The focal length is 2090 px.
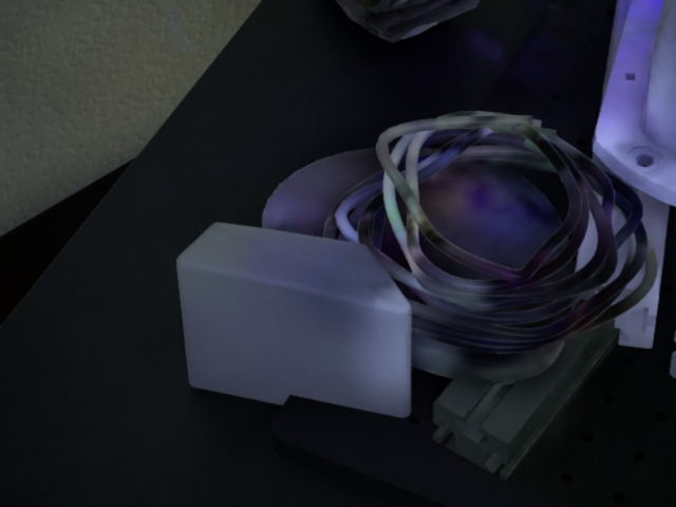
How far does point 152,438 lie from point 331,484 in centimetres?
8.9

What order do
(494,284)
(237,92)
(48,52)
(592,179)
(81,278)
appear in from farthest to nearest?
(48,52) → (237,92) → (81,278) → (592,179) → (494,284)

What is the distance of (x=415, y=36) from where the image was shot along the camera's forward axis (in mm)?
1170

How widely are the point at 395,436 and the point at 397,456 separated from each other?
0.012 m

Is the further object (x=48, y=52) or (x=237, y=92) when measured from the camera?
(x=48, y=52)

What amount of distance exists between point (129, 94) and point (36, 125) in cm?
10.4

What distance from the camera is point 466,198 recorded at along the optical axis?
100.4 cm

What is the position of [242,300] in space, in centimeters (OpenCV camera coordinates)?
(-4.3, 2.1, 94.6)

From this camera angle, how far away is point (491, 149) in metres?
1.007

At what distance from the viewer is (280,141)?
3.664 feet

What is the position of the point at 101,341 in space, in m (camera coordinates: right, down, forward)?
(-0.116, 0.043, 1.025)

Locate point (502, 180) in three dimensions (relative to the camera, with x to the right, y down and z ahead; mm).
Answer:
(80, -36, 1013)

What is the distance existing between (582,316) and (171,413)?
20.4 centimetres

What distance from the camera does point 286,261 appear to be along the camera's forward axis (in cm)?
93.9

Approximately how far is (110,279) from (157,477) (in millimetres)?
128

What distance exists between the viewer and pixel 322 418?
973 mm

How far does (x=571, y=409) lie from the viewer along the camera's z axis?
973 mm

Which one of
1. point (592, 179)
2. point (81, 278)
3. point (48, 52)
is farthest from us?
point (48, 52)

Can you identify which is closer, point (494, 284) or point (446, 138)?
point (494, 284)

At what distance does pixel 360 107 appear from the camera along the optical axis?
1133 millimetres

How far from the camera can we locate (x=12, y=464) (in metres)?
0.976

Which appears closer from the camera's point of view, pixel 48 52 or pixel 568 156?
pixel 568 156

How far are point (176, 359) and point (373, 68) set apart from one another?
0.748ft
